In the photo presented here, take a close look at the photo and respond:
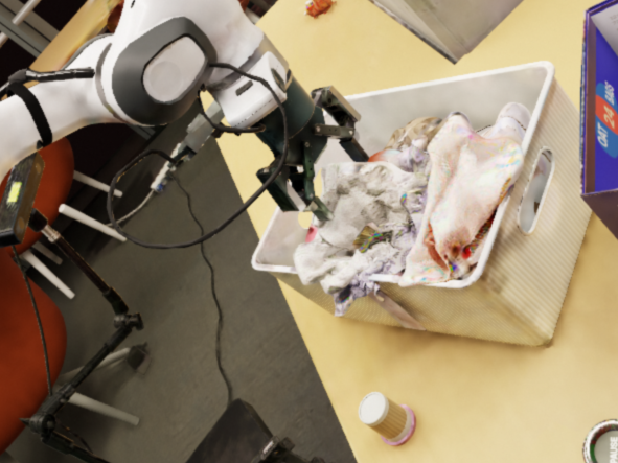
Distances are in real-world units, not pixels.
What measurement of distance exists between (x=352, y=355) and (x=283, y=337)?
1379mm

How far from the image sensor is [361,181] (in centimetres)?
88.8

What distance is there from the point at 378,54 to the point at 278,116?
70.0 cm

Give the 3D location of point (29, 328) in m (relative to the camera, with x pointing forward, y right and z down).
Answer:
(2.490, -0.894, 0.311)

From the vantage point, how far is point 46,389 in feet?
8.26

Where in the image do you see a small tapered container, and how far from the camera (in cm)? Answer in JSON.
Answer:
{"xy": [379, 419], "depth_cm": 92.3}

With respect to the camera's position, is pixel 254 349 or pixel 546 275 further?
pixel 254 349

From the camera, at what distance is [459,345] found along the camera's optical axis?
97.5 cm

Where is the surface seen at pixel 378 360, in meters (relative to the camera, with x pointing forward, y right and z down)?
(1.053, 0.090, 0.168)

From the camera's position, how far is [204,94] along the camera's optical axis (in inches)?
76.59

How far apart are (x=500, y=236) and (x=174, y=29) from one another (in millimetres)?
391

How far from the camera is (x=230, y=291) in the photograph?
9.163 feet

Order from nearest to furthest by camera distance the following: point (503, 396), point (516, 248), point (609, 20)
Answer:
point (609, 20) < point (516, 248) < point (503, 396)

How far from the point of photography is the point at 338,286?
35.41 inches

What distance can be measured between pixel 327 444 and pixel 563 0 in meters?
1.32

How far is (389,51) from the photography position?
4.763 feet

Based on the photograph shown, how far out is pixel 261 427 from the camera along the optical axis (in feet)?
3.74

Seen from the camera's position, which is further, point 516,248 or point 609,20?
point 516,248
